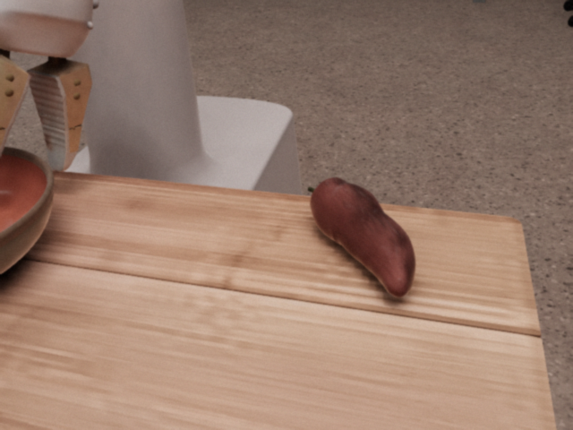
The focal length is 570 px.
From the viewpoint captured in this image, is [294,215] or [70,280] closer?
[70,280]

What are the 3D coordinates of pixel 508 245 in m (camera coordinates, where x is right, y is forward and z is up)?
(0.171, 0.438, -0.023)

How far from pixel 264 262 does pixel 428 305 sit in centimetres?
12.5

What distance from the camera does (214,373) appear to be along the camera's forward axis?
0.339m

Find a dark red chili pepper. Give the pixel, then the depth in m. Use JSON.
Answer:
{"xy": [353, 221], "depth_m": 0.411}

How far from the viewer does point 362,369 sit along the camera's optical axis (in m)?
0.336

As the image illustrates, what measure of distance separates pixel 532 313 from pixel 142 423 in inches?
9.87

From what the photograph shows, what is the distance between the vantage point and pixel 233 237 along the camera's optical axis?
0.462m

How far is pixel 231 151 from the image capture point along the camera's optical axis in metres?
1.010

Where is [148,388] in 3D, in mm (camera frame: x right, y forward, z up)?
(-80, 331, -101)

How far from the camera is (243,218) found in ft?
1.600

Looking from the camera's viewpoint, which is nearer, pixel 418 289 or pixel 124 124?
pixel 418 289

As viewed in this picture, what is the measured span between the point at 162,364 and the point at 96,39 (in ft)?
1.746

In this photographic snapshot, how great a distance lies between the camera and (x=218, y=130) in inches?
42.94

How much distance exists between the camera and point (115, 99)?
2.550ft

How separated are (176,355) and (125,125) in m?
0.515

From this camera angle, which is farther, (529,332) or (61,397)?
(529,332)

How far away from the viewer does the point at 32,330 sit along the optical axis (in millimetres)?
378
